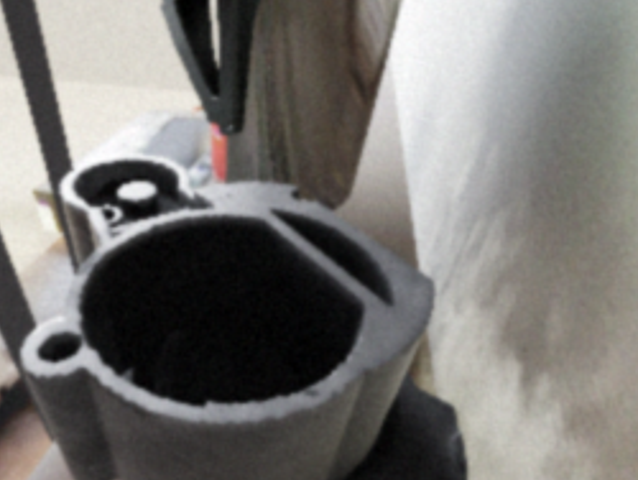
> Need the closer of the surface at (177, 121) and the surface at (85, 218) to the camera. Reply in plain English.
Pretty sure it's the surface at (85, 218).
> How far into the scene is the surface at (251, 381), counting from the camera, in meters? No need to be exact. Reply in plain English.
Close to 0.14 m.
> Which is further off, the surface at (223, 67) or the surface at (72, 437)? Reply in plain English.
That's the surface at (223, 67).
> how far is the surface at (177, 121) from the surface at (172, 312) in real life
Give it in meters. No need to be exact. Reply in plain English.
Looks like 1.68 m.
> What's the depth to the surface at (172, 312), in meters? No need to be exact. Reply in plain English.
The surface at (172, 312) sits about 0.14 m away.
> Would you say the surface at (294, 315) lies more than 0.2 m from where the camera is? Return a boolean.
false
